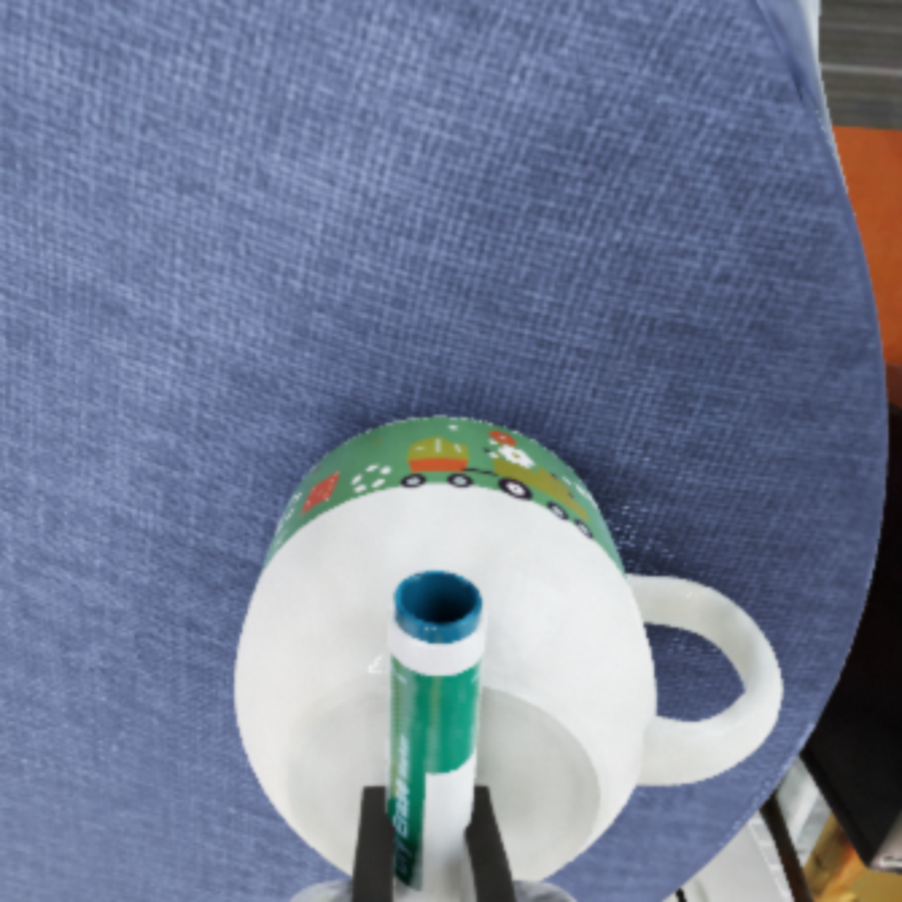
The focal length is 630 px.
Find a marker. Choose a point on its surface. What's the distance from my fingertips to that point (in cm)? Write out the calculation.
Where the fingertips would meet: at (426, 830), depth ~ 14.0 cm
Marker: at (429, 806), depth ~ 11.7 cm
Forward = object depth - fingertip depth = 11.7 - 14.0 = -2.3 cm
Right of the fingertips ~ 0.0 cm
Down from the fingertips ~ -2.0 cm
Total distance = sqrt(forward**2 + right**2 + down**2) = sqrt((-2.3)**2 + 0.0**2 + (-2.0)**2) = 3.0 cm
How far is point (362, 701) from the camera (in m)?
0.14
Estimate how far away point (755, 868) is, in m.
1.03
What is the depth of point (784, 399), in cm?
19.8
